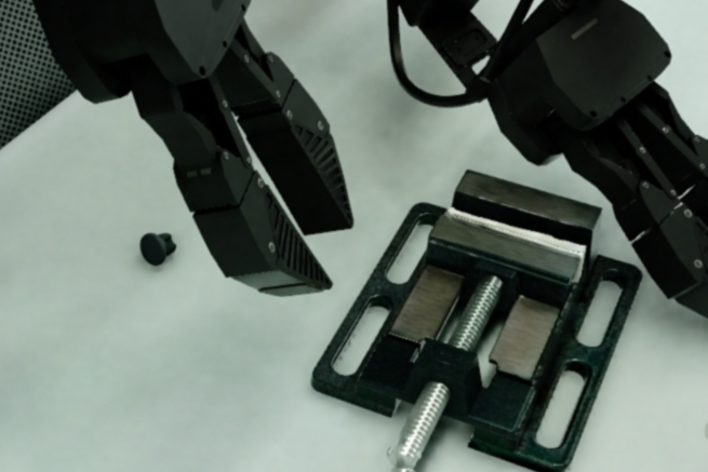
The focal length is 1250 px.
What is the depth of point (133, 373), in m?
0.649
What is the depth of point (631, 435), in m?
0.616
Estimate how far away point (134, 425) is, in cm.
62.4
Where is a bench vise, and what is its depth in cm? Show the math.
Position in the image: (484, 250)
Edge pixels: (353, 304), (580, 440)
Span in the image = √((580 - 353)² + (440 - 304)²) = 265 px
Real span ≈ 13.9 cm
Distance from the camera = focal length × real span / span in the image = 1250 × 13.9 / 265 = 65.6 cm
